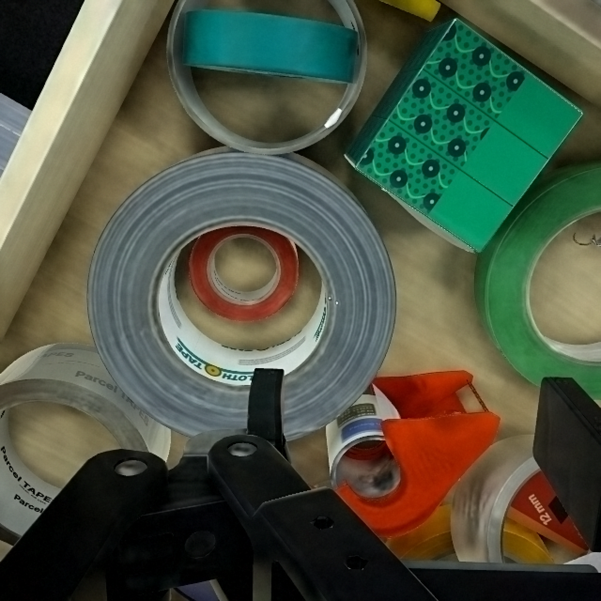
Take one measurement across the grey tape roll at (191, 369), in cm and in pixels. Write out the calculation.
Actual size ≈ 13.9 cm
Edge pixels: (87, 285), (397, 300)
Apparent size = √((397 − 87)² + (300 − 285)²) = 310 px
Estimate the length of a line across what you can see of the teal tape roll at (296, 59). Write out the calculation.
Actual size ≈ 7.0 cm
Edge pixels: (184, 35), (356, 55)
Apparent size = √((356 − 184)² + (55 − 35)²) = 173 px
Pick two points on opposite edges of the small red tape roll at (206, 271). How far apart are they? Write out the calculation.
Actual size ≈ 5.3 cm
Edge pixels: (188, 273), (298, 273)
Apparent size = 298 − 188 = 110 px
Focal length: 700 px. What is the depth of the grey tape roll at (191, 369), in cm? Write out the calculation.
Distance = focal length × actual size ÷ apparent size = 700 × 13.9 ÷ 310 = 31.4 cm
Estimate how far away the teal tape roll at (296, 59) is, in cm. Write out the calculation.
Distance = focal length × actual size ÷ apparent size = 700 × 7.0 ÷ 173 = 28.3 cm
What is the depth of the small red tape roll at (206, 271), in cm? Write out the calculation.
Distance = focal length × actual size ÷ apparent size = 700 × 5.3 ÷ 110 = 33.7 cm
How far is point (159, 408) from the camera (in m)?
0.330
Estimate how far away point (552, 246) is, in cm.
36.1
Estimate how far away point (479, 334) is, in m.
0.374
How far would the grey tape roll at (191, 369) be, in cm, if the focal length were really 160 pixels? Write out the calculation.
Distance = focal length × actual size ÷ apparent size = 160 × 13.9 ÷ 310 = 7.2 cm
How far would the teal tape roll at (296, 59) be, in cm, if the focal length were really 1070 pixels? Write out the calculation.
Distance = focal length × actual size ÷ apparent size = 1070 × 7.0 ÷ 173 = 43.3 cm
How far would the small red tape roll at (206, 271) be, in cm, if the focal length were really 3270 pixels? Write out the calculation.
Distance = focal length × actual size ÷ apparent size = 3270 × 5.3 ÷ 110 = 157.6 cm
